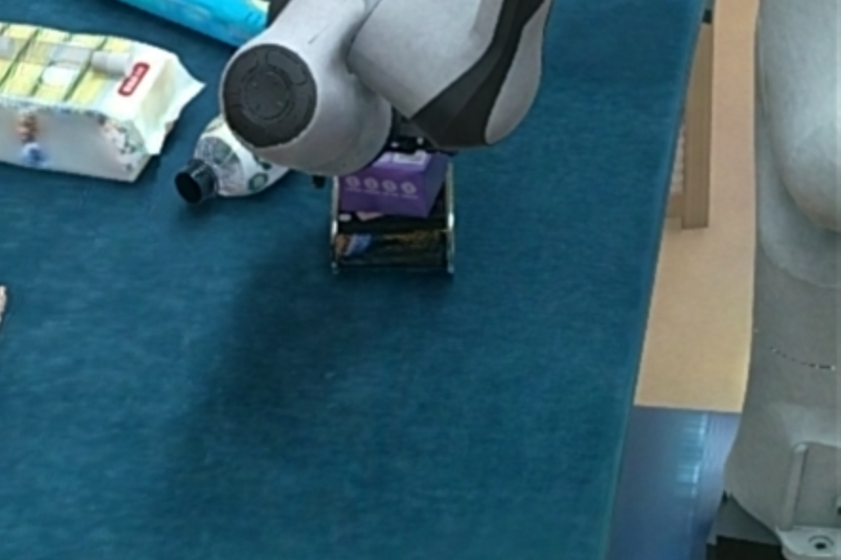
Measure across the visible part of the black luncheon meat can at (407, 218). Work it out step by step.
Real span ≈ 9.4 cm
Endpoints: (332, 218), (453, 218)
Span in pixels = 453 − 332 = 121 px
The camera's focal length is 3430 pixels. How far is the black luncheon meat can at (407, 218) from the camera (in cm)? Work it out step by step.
Depth = focal length × real span ÷ span in pixels = 3430 × 9.4 ÷ 121 = 266.5 cm
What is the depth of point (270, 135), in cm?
229.5
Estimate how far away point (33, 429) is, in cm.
252.9
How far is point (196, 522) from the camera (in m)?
2.430
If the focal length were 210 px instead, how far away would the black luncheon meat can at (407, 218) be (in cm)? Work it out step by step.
Depth = focal length × real span ÷ span in pixels = 210 × 9.4 ÷ 121 = 16.3 cm
